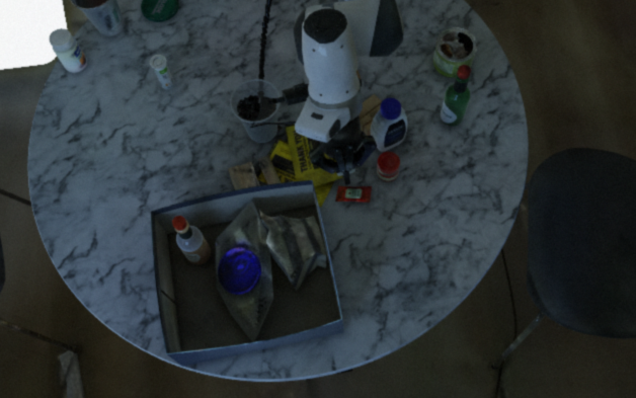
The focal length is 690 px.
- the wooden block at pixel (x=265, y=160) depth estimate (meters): 1.4
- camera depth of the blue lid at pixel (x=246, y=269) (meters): 1.3
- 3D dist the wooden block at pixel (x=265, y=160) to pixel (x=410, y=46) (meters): 0.4
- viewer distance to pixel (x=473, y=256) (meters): 1.3
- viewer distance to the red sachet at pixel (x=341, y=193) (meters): 1.4
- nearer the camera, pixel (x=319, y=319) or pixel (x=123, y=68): pixel (x=319, y=319)
